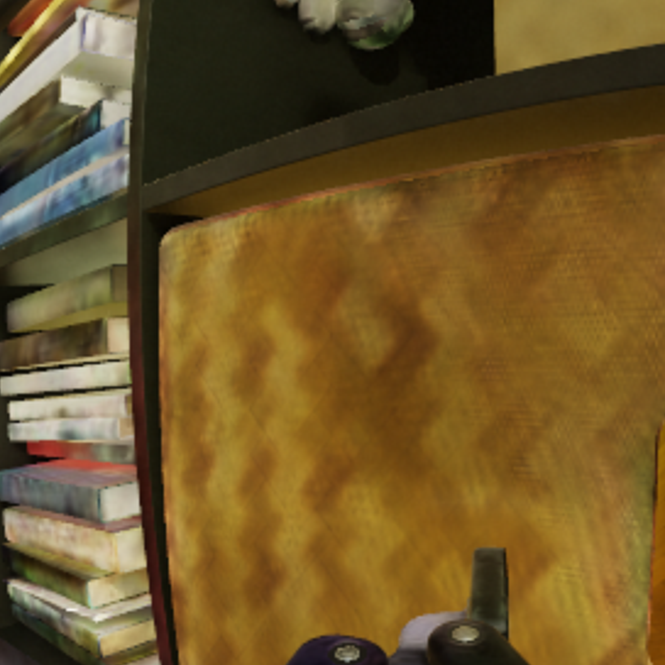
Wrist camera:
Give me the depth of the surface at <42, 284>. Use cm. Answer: Close to 76.9 centimeters.
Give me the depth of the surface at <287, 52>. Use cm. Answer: Close to 54.2 centimeters.
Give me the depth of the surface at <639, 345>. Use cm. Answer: Close to 25.1 centimeters.
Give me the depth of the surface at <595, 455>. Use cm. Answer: Close to 26.1 centimeters.
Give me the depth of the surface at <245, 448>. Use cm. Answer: Close to 39.7 centimeters.
